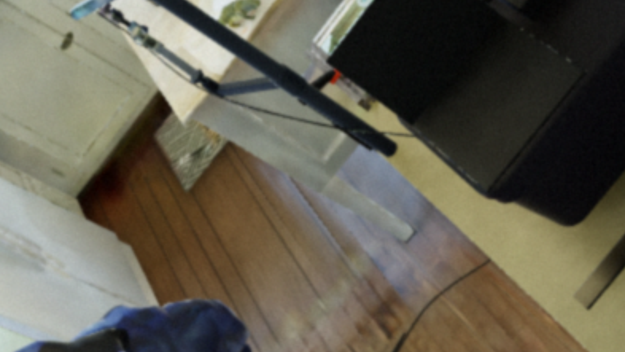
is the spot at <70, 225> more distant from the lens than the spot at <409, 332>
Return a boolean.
True
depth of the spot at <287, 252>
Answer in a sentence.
The spot at <287, 252> is at a depth of 12.6 ft.
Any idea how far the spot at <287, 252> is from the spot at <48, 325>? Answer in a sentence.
A string stretched from the spot at <287, 252> to the spot at <48, 325> would measure 2.8 ft.
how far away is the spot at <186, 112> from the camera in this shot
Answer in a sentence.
In this image, the depth of the spot at <186, 112> is roughly 9.5 ft.
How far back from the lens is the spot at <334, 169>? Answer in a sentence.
The spot at <334, 169> is at a depth of 10.5 ft.
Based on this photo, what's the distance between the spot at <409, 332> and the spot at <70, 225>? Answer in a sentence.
The distance from the spot at <409, 332> to the spot at <70, 225> is 4.9 ft.
